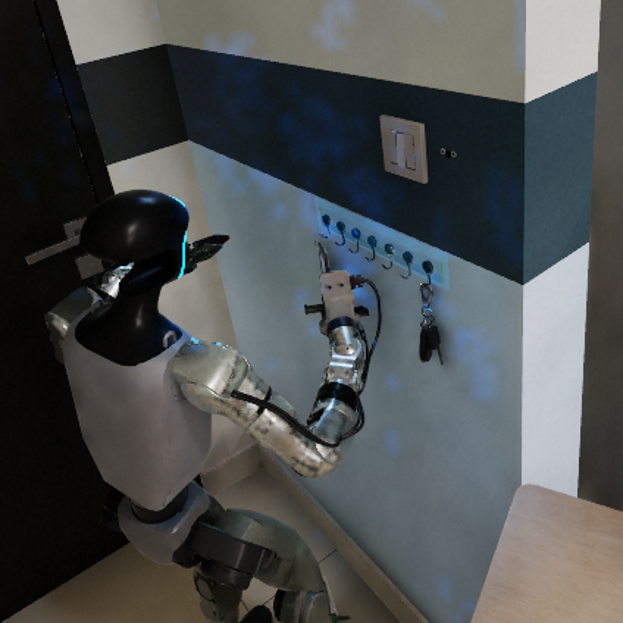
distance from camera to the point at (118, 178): 1.51 m
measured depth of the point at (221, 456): 2.05 m
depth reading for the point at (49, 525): 1.80 m
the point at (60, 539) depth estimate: 1.84 m
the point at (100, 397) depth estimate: 0.92 m
